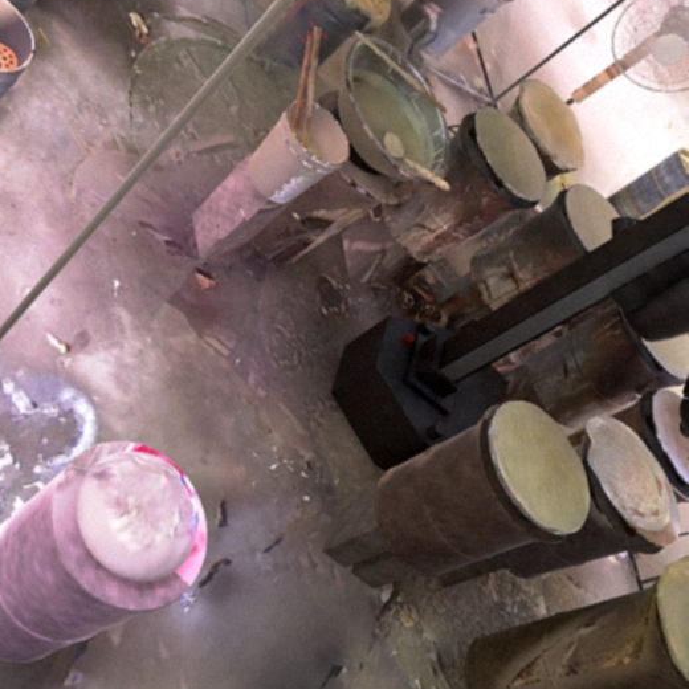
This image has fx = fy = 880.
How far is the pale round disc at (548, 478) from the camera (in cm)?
243.2
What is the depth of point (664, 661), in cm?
251.3
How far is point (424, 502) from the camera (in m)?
2.576
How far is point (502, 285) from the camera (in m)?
3.572
